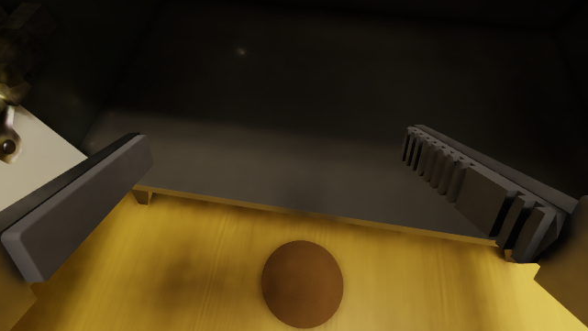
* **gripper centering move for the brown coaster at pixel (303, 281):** right 0.035 metres; down 0.217 metres
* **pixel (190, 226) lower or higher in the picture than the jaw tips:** lower
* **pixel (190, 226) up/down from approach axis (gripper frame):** down 0.184 metres
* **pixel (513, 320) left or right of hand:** right
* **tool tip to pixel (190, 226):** 0.287 metres
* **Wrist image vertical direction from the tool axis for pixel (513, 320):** down
